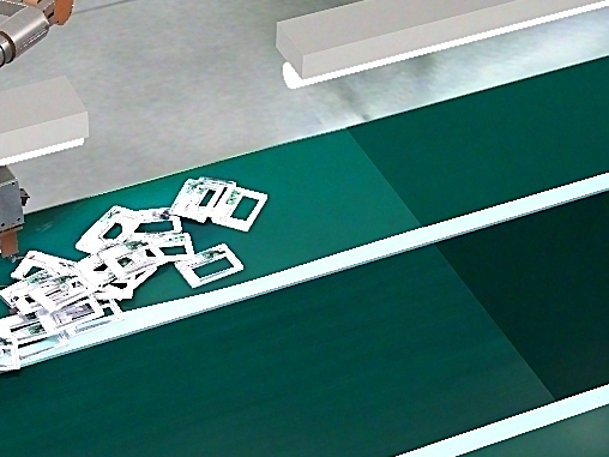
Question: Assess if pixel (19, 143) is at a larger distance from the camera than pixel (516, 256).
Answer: no

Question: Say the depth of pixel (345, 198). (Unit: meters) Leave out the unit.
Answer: 3.26

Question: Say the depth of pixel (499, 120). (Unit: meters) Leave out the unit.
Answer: 3.43

